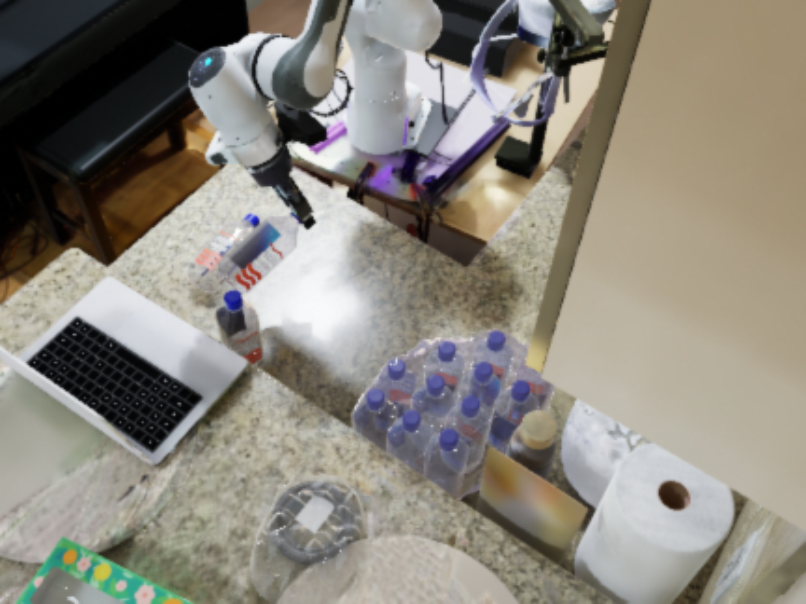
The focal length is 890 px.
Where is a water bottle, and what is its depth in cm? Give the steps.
Pixel: (254, 248)
Edges: (227, 284), (294, 218)
Size in pixels = √((294 - 227)² + (284 - 218)²) = 94 px
Physical size ≈ 16.1 cm
Distance from the camera = focal length × physical size / size in pixels = 890 × 16.1 / 94 = 152.4 cm
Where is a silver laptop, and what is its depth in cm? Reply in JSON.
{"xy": [79, 360], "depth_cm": 142.3}
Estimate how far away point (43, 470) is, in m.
1.315
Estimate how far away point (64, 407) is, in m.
1.382
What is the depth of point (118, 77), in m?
2.654
